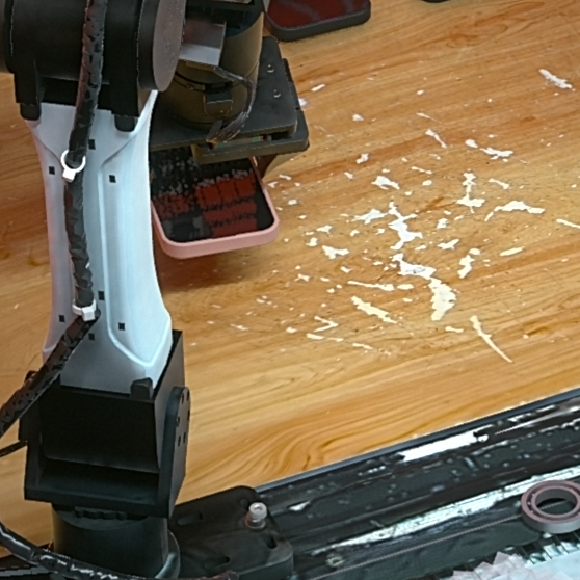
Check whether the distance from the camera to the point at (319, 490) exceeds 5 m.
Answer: No.
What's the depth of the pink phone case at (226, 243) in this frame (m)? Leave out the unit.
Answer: 2.52
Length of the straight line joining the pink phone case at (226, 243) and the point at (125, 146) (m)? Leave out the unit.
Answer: 0.39
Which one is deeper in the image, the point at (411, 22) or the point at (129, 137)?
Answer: point at (411, 22)
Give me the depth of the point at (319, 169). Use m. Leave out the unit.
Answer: 2.66
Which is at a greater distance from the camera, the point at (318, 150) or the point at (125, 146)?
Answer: point at (318, 150)
